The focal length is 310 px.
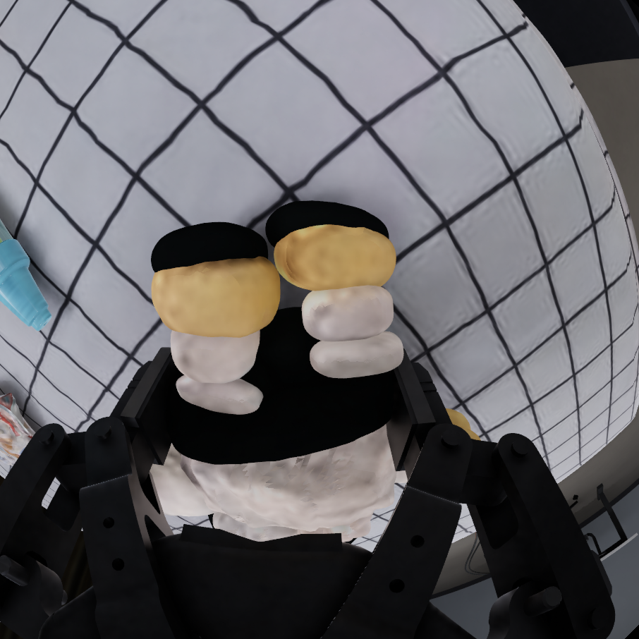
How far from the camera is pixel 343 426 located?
0.09 metres

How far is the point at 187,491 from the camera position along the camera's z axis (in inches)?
3.79

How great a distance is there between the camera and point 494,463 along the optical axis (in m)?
0.06

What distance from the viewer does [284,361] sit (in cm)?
9.2

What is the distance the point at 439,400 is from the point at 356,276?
1.76 inches

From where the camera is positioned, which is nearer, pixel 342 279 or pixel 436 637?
pixel 436 637

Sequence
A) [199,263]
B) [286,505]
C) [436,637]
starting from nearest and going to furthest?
[436,637] → [199,263] → [286,505]

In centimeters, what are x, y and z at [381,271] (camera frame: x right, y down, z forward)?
(1.7, -1.3, 8.1)

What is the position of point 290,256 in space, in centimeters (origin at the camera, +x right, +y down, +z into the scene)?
(-0.7, -1.6, 7.9)

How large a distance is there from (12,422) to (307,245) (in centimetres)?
24.6

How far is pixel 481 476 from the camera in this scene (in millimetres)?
63

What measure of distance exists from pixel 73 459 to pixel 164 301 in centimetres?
5.1

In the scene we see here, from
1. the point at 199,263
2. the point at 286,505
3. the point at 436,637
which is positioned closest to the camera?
the point at 436,637

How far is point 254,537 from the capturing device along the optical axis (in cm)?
9.8

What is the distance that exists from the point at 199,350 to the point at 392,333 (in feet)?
0.18

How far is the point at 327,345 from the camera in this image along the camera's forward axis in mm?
85

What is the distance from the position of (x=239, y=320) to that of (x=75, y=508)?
0.07m

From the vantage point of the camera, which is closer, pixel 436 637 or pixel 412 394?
pixel 436 637

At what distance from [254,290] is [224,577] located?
0.06m

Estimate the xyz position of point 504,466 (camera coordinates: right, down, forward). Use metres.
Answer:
(0.044, 0.035, 0.060)

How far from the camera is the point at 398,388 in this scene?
0.290 ft

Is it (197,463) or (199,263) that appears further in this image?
(197,463)

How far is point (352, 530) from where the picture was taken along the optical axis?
95 mm
